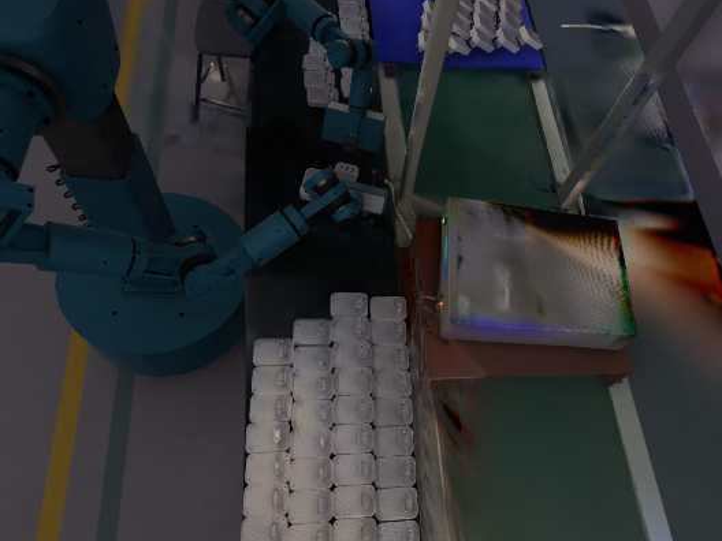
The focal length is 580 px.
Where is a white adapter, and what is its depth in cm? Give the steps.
Position in the image: (260, 384)
Edges: (251, 380), (292, 380)
Apparent span = 292 - 251 = 41 px
Actual span ~ 8.3 cm
Distance from the camera = focal length * actual span / apparent span = 580 * 8.3 / 41 = 117.4 cm
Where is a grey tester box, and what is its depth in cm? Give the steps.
Position in the image: (505, 261)
Edges: (441, 267), (628, 279)
Apparent span = sqrt((628 - 441)**2 + (279 - 267)**2) = 187 px
Actual span ~ 41.2 cm
Distance from the camera = focal length * actual span / apparent span = 580 * 41.2 / 187 = 127.8 cm
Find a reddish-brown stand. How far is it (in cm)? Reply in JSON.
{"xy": [492, 358], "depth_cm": 122.6}
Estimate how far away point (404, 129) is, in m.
1.657
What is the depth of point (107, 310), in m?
1.704
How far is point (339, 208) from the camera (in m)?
1.132
